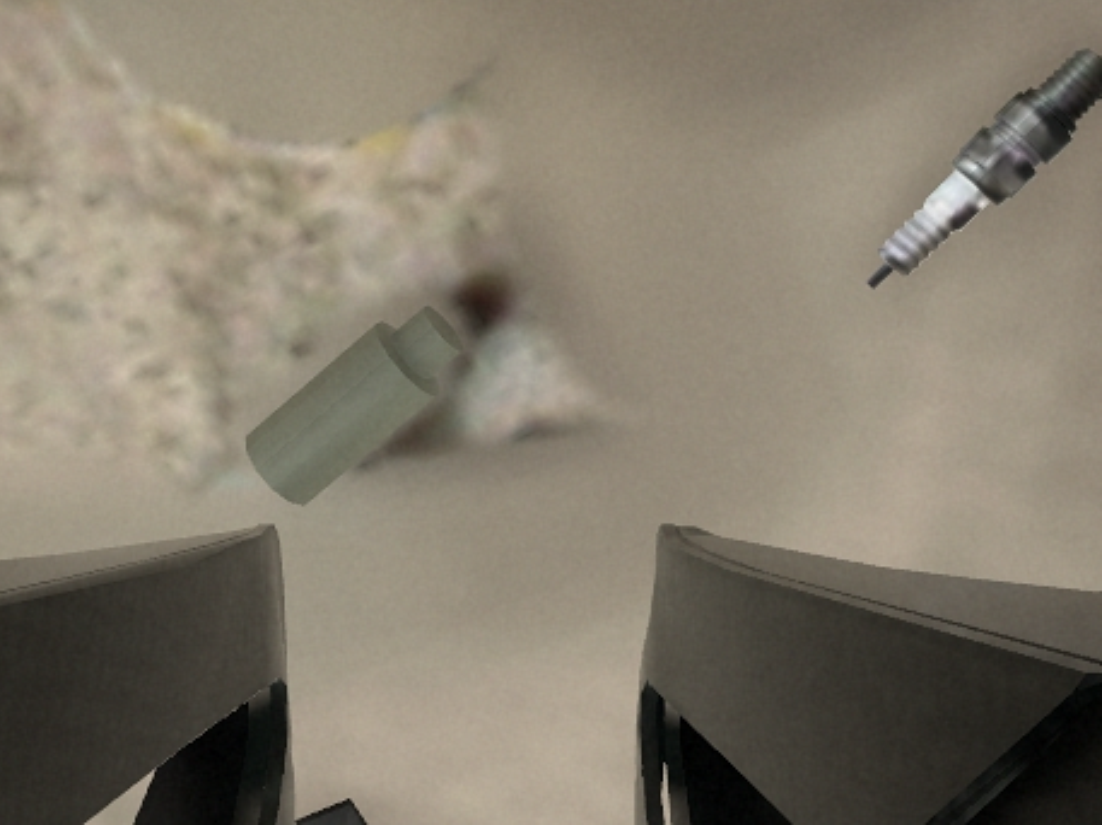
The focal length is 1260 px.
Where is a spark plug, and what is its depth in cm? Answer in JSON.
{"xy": [987, 170], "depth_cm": 31.6}
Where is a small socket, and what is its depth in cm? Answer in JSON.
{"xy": [278, 454], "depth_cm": 33.6}
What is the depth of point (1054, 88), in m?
0.313
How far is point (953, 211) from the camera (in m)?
0.322
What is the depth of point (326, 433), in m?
0.333
